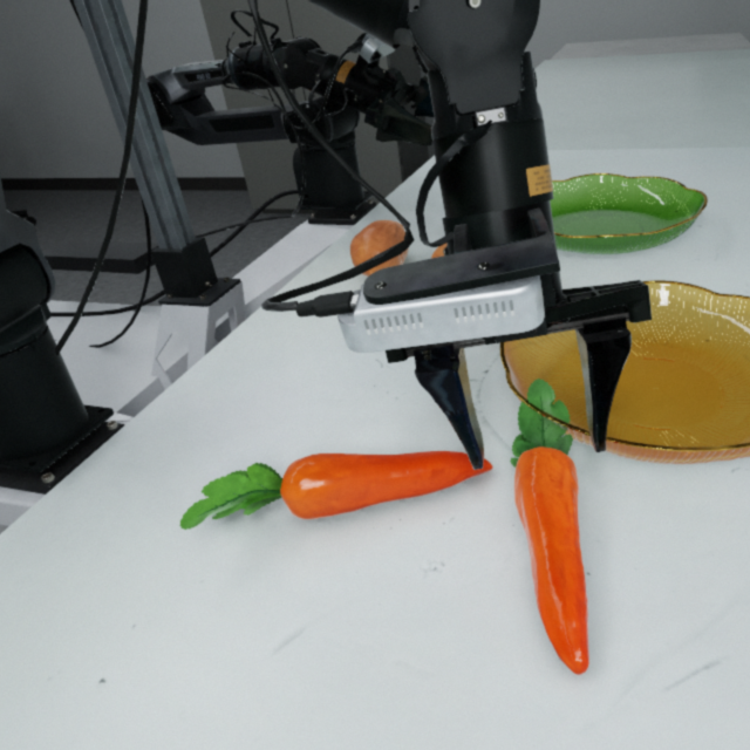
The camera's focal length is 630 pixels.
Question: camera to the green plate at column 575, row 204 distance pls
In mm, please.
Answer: 895

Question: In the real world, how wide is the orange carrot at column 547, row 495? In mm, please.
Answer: 30

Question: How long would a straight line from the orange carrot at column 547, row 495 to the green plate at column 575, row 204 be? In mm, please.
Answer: 617

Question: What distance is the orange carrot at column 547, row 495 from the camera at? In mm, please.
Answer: 377

